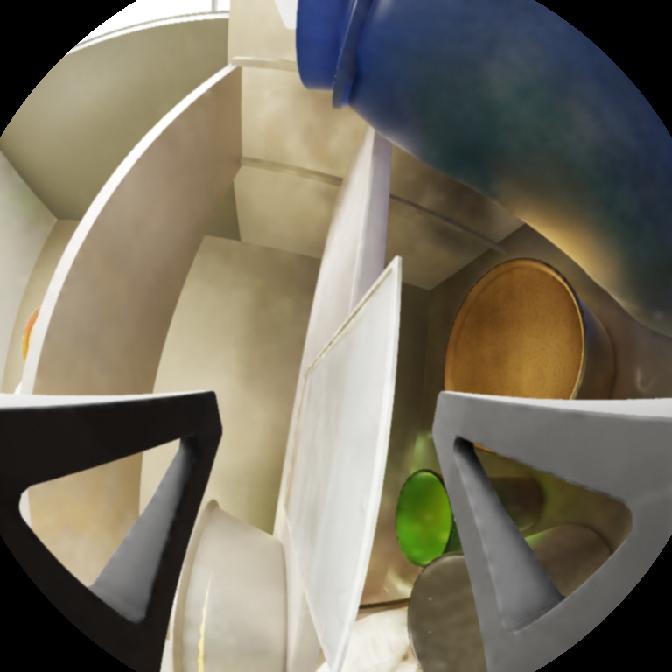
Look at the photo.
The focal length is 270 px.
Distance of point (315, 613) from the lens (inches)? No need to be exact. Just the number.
6
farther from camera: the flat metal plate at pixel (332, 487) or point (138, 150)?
point (138, 150)
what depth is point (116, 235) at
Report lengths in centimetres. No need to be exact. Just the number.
33
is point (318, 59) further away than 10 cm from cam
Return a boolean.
True
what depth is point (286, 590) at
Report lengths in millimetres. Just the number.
291
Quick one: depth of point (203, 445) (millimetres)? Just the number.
59
